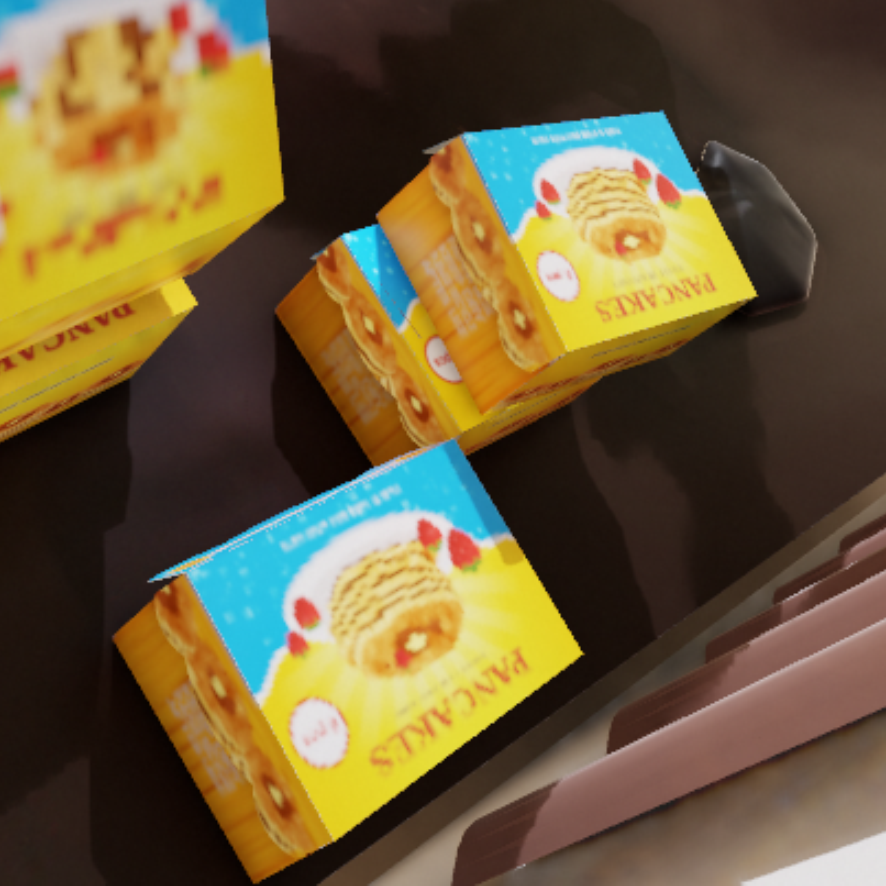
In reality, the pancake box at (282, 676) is 4.6 inches wide.
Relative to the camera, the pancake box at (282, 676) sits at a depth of 21.0 inches.
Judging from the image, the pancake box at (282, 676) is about 6.9 inches long.
